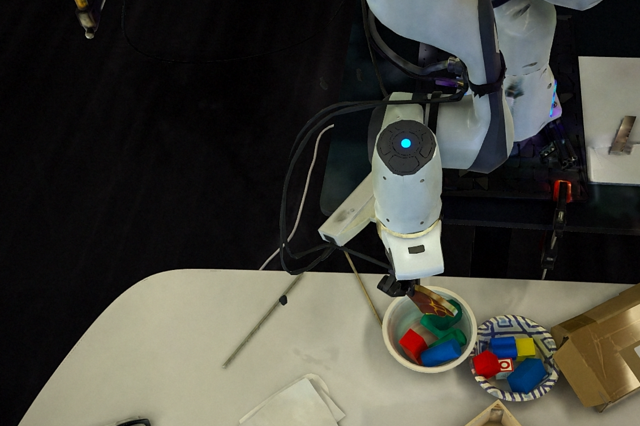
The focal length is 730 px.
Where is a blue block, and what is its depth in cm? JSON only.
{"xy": [440, 353], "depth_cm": 116.9}
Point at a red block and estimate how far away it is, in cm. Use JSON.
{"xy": [492, 366], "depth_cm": 115.7}
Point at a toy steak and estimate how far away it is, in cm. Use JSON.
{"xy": [434, 305], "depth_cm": 112.7}
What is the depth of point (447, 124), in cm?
91.3
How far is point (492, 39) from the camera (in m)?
0.80
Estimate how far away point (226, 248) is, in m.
2.27
